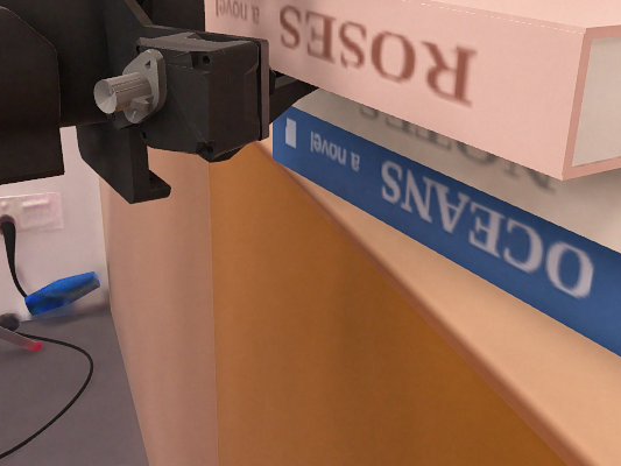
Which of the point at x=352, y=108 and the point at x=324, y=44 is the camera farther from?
The point at x=352, y=108
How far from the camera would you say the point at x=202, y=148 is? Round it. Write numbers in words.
Eighteen centimetres
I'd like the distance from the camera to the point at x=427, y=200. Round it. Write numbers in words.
Thirty-one centimetres
